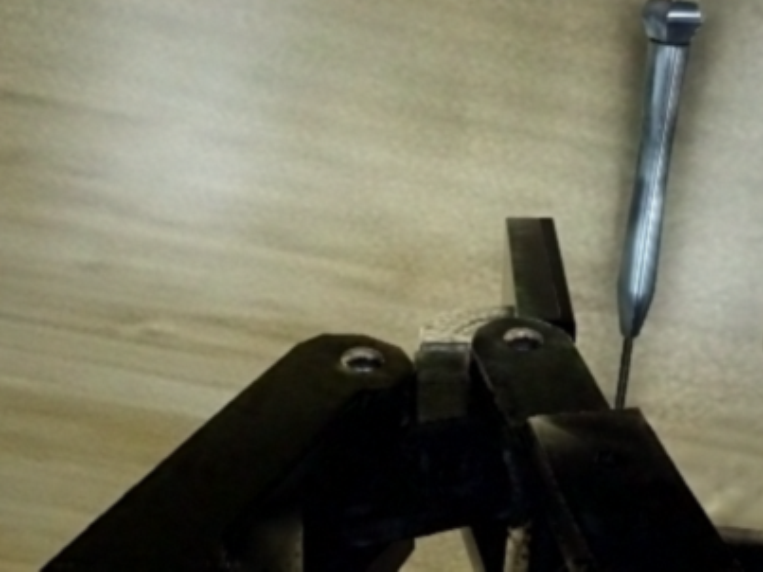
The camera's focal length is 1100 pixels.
- In which lateral direction, left or right, does the surface at (313, 33) sit relative to the gripper?
= left
- I'm the arm. In my wrist camera, how far is the surface at (745, 411) above or below where I'm pointing? I need it in centimeters.
= 5.1 down
- Give the vertical distance between the gripper's pointing direction and the surface at (313, 33) in the hand-mounted camera view. I need it in centimeters.
= 3.0 up
- Tell me the distance from the viewpoint to the surface at (313, 33). I need it in centimeters. Leave out the unit.
= 20.0
